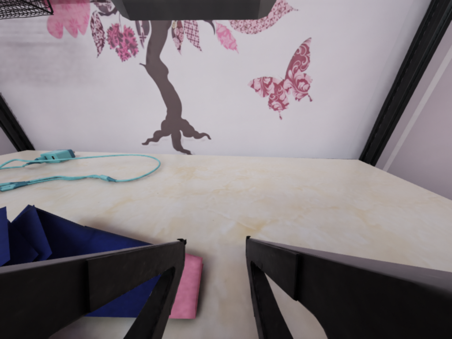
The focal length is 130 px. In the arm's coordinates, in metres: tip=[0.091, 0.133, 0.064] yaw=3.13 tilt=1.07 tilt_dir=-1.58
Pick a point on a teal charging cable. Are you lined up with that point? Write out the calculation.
Teal charging cable: at (6, 186)
Where the gripper would land if it went straight down: (217, 302)
Gap right in the picture ≈ -0.390 m
Gap up in the picture ≈ 0.157 m
Picture right, in the arm's axes = (cos(yaw), sin(yaw)) = (cos(3.13), sin(3.13)) = (-1.000, 0.012)
Picture up, in the arm's axes = (-sin(yaw), cos(yaw)) = (-0.012, -1.000)
Move = gap right × picture right + gap up × picture up = -0.390 × (-1.000, 0.012) + 0.157 × (-0.012, -1.000) = (0.388, -0.162) m
Target = tip + move = (0.091, 0.133) + (0.388, -0.162) = (0.479, -0.029) m
Length of the move = √(0.388² + (-0.162)²) = 0.420 m
Lined up (within 0.02 m)? 0.420 ≥ 0.02, so no
